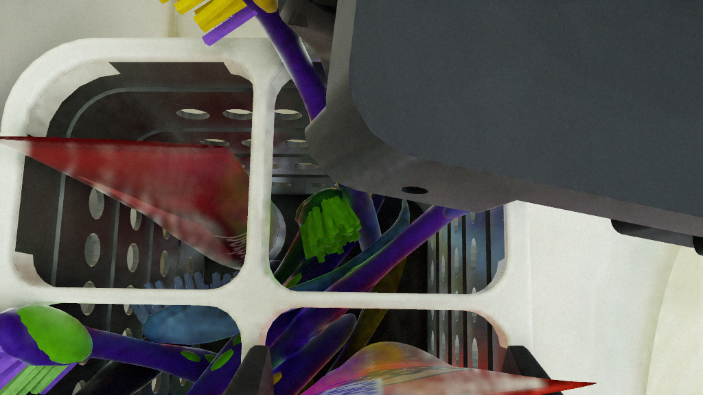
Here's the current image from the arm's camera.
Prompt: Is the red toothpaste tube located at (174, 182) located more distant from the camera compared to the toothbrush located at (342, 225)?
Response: no

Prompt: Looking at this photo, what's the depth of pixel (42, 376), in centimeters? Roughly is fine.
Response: 14 centimeters

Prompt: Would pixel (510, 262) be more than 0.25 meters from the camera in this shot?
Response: no

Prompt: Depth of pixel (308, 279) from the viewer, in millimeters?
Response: 218 millimeters

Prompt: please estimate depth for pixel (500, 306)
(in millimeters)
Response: 134 millimeters

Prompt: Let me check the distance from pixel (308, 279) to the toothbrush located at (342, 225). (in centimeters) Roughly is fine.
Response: 4 centimeters

